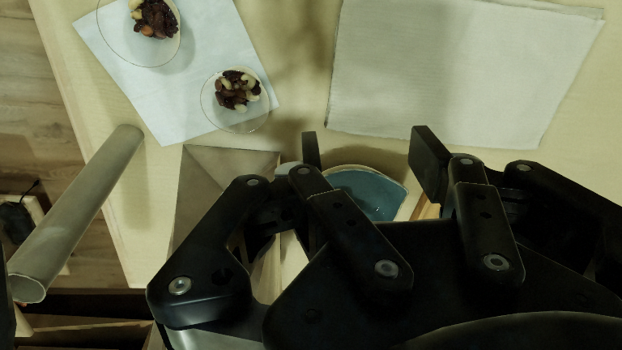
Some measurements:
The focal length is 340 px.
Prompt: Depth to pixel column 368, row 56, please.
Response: 47.5 cm

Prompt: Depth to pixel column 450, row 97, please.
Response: 52.1 cm

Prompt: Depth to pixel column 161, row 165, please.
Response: 57.6 cm

